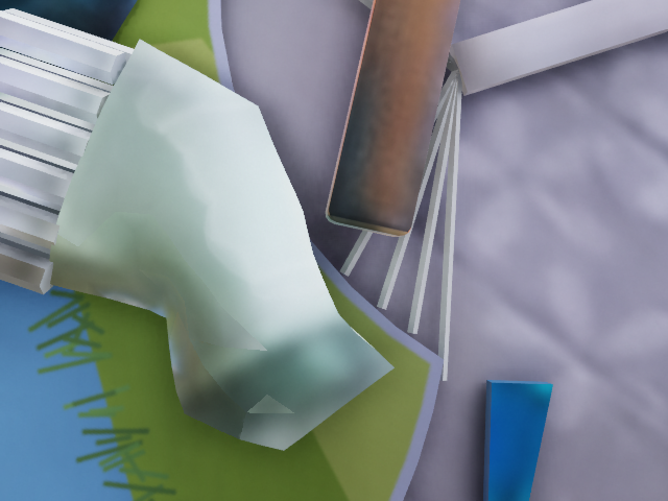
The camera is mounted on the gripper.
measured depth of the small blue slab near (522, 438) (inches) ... 6.6
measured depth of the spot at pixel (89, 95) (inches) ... 5.9
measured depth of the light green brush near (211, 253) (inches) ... 5.5
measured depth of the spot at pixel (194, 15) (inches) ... 6.7
